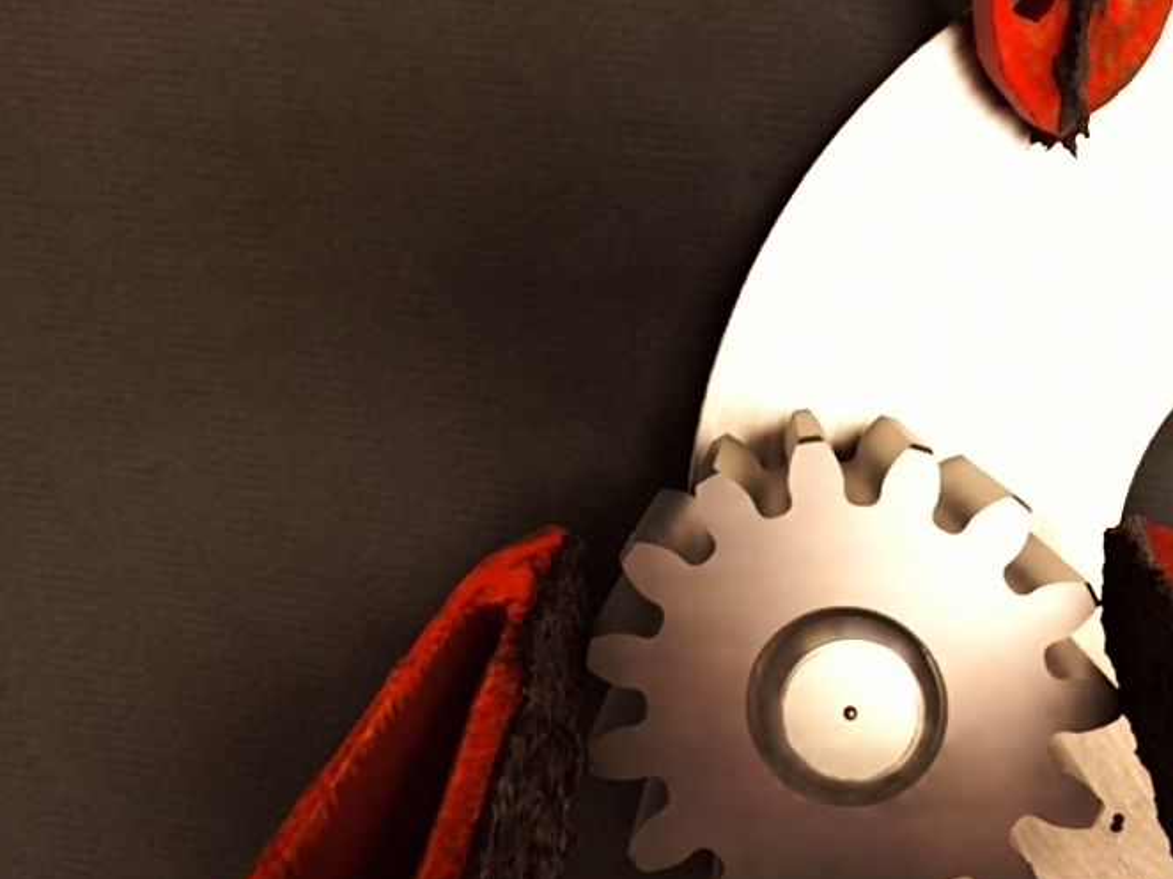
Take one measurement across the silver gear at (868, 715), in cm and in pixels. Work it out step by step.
Physical span: about 3.7 cm
Endpoints: (627, 542), (1015, 822)
Span in the image = sqrt((1015 - 627)^2 + (822 - 542)^2) = 478 px
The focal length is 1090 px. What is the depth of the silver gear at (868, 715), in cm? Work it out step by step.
Depth = focal length * physical span / span in the image = 1090 * 3.7 / 478 = 8.4 cm
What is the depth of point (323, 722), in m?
0.123
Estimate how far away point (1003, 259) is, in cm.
11.0
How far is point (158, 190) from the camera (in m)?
0.124
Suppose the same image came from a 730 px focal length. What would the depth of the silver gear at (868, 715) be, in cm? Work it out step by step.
Depth = focal length * physical span / span in the image = 730 * 3.7 / 478 = 5.7 cm
